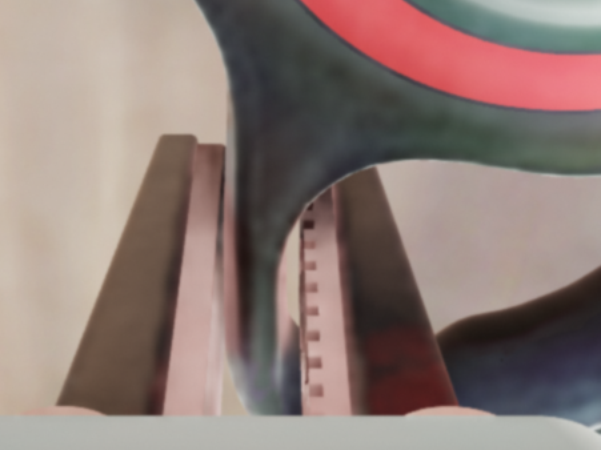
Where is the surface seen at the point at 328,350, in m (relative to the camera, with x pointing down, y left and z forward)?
(0.010, -0.002, 0.115)

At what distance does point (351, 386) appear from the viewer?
0.110 m

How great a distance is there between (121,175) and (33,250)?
28 millimetres

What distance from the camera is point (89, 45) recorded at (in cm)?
26.4

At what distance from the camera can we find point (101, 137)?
0.912ft

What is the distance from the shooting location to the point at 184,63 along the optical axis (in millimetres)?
267

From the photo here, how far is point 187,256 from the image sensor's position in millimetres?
129

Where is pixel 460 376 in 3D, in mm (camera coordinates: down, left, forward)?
(17, -18, 160)

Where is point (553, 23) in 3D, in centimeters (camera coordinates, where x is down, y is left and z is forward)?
(-1.7, -2.1, 11.6)

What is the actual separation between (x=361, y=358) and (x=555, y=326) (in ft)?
0.173

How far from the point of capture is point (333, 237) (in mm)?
133

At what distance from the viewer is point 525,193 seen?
288mm

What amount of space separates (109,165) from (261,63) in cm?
16.8

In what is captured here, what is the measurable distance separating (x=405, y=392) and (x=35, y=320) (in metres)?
0.212

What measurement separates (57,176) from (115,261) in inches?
6.35

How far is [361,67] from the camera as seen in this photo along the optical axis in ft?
0.390

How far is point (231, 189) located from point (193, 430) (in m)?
0.094

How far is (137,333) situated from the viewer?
4.55 inches
